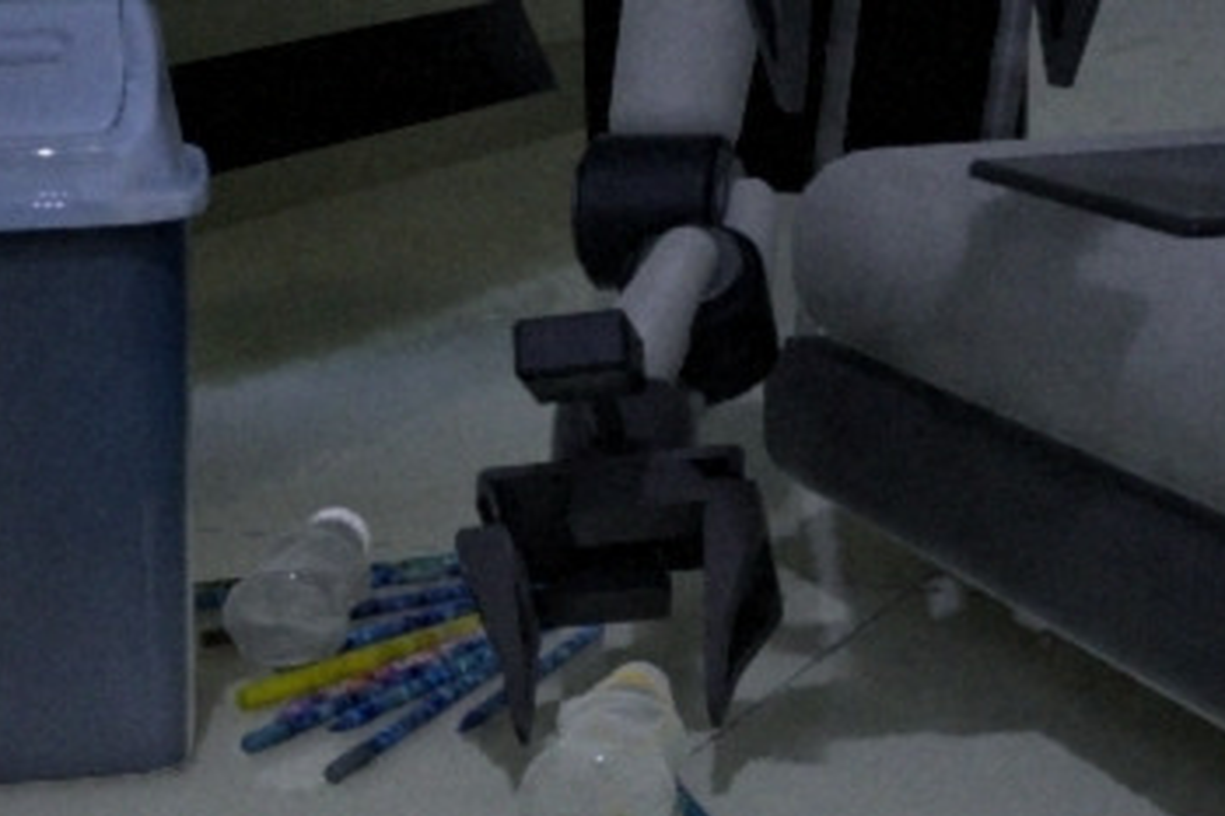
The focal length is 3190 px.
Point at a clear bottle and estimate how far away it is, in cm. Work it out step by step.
Position in the image: (596, 754)
Edge pixels: (553, 749), (675, 783)
Apparent size = sqrt((675 - 553)^2 + (783 - 749)^2) = 127 px
True size: about 4.4 cm
Distance from the camera = focal length * true size / apparent size = 3190 * 4.4 / 127 = 110.5 cm
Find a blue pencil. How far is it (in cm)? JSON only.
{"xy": [481, 677], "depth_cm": 131.1}
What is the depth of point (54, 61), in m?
1.160
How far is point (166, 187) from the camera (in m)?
1.149
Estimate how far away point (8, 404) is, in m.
1.154
